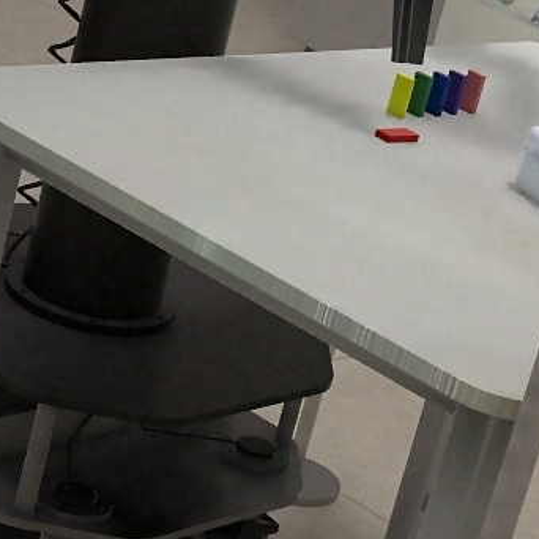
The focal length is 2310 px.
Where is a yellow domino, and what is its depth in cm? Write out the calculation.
Position in the image: (402, 95)
Edge pixels: (394, 116), (406, 75)
Span in the image = √((406 − 394)² + (116 − 75)²) = 43 px
Physical span ≈ 4.2 cm
Depth = focal length × physical span / span in the image = 2310 × 4.2 / 43 = 225.6 cm
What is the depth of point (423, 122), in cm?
230.7
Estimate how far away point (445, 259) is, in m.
1.934
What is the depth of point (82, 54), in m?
2.420
